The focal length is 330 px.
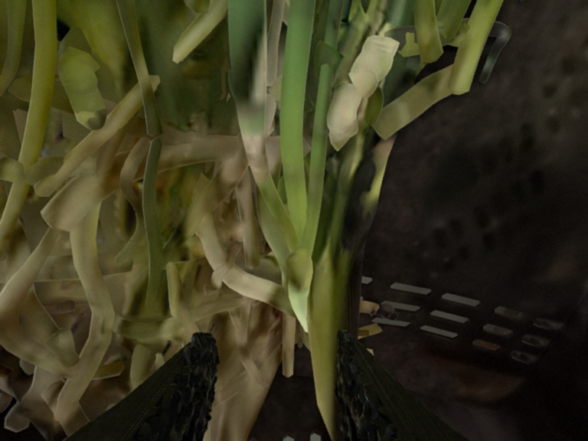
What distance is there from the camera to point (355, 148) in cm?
17.4

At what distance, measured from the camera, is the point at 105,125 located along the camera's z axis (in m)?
0.119

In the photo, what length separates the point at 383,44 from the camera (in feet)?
0.408

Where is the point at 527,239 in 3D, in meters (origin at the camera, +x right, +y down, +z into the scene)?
(0.149, 0.012, 0.209)

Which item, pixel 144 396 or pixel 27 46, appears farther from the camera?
pixel 27 46

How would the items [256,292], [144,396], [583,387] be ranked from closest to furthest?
[144,396]
[256,292]
[583,387]

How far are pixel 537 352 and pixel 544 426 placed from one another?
50 millimetres

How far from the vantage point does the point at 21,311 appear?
0.123m

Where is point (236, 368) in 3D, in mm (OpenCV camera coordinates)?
(-33, 87, 192)

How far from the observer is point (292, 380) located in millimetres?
245

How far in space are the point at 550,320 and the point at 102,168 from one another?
29.2 centimetres

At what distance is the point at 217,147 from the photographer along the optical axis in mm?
149

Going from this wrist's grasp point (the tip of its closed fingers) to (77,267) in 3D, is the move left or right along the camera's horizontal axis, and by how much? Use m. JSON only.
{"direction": "left", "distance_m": 0.082}

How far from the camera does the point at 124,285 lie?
0.155m

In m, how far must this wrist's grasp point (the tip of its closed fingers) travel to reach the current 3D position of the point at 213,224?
0.083

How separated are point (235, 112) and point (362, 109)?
0.207ft

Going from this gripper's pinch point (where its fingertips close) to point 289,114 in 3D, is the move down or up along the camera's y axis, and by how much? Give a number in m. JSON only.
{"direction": "up", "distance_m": 0.082}

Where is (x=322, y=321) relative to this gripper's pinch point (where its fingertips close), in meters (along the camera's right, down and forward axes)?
(0.019, 0.010, 0.059)

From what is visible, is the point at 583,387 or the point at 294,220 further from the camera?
the point at 583,387

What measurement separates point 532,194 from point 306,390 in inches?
7.79

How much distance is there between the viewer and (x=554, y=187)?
19.6cm

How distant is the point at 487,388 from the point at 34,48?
1.125ft

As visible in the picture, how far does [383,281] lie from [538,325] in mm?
123

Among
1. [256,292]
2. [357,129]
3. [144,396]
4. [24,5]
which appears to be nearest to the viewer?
[144,396]

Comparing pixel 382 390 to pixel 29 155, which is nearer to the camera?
pixel 382 390

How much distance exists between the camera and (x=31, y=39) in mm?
105

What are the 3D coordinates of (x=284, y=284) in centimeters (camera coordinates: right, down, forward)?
(-0.5, 3.5, 18.0)
